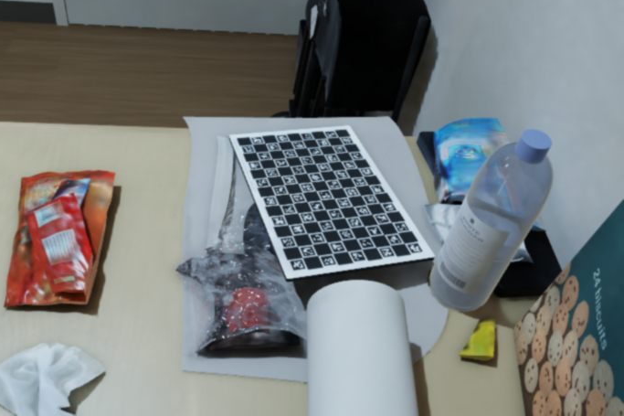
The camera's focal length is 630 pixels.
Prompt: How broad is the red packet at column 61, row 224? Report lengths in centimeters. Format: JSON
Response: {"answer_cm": 6.4}

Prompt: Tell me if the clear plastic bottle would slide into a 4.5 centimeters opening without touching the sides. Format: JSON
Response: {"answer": false}

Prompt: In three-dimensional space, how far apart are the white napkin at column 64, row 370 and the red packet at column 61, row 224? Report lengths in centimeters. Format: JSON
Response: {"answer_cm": 18.3}

